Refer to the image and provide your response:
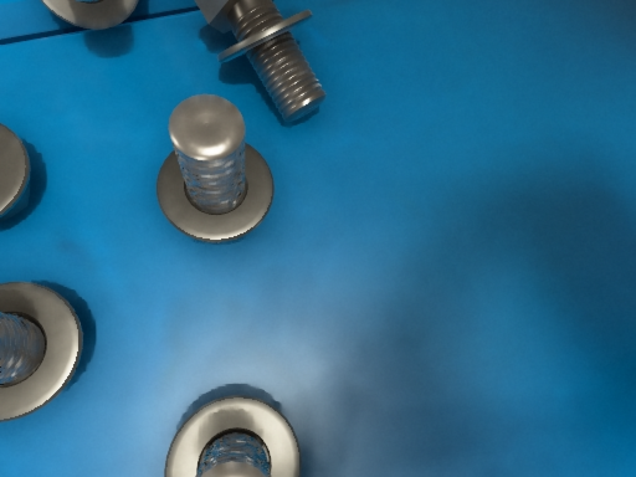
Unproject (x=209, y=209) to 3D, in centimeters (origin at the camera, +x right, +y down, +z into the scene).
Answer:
(-3.0, -0.8, 12.1)

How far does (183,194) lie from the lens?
122 millimetres

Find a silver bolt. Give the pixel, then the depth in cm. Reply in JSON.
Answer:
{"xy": [221, 155], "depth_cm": 9.2}

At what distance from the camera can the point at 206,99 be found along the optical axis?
0.307ft

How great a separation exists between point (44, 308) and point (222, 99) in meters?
0.069

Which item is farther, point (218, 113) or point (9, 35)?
point (9, 35)

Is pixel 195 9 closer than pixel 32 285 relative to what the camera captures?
No

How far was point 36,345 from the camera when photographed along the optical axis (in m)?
0.104

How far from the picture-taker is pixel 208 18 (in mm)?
132

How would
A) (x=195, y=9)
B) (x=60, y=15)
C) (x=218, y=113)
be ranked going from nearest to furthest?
(x=218, y=113), (x=60, y=15), (x=195, y=9)

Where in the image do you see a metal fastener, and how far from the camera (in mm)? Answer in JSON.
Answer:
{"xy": [181, 454], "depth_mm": 105}

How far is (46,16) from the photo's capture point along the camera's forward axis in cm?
14.9

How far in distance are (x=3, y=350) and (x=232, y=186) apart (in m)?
0.060

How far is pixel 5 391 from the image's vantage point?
10.3cm

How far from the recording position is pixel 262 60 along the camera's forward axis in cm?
13.4

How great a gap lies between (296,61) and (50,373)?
10.8cm

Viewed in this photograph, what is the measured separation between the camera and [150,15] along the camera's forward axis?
0.160 meters

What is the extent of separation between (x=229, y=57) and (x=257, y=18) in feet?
0.048

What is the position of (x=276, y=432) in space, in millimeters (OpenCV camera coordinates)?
(-10, 49, 110)
